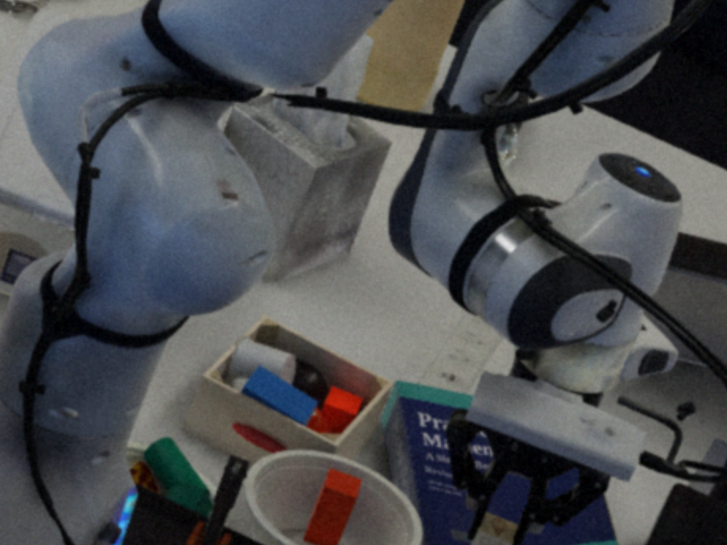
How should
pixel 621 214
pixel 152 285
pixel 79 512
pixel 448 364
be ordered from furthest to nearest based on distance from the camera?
1. pixel 448 364
2. pixel 621 214
3. pixel 79 512
4. pixel 152 285

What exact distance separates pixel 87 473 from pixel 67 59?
11.38 inches

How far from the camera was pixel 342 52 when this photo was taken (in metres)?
2.332

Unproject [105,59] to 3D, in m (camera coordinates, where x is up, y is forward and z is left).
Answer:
(0.141, 2.358, 0.170)

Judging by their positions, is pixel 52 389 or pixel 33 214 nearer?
pixel 52 389

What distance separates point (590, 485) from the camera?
9.141 feet

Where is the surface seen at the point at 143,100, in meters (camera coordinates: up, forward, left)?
(0.112, 2.323, 0.143)

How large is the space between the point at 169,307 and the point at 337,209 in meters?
1.019

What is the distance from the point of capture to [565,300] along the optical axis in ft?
8.519

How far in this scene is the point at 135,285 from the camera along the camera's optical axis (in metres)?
2.309

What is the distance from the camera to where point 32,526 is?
7.971 ft

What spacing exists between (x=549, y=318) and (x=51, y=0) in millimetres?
1151

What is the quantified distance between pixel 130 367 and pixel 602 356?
447 millimetres

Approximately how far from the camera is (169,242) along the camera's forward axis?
7.469 ft

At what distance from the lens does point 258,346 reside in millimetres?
3090

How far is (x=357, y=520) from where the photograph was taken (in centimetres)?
300.7

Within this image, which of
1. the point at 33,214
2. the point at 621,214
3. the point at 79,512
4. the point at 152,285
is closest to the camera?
the point at 152,285

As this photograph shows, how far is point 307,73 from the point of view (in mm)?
2322

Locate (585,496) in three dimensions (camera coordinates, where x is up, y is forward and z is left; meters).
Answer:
(-0.176, 2.792, -0.174)

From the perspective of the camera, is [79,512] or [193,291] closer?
[193,291]

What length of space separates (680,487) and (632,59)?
3.041 ft

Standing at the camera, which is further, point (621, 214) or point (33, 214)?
point (33, 214)

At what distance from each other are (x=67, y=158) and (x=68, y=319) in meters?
0.108
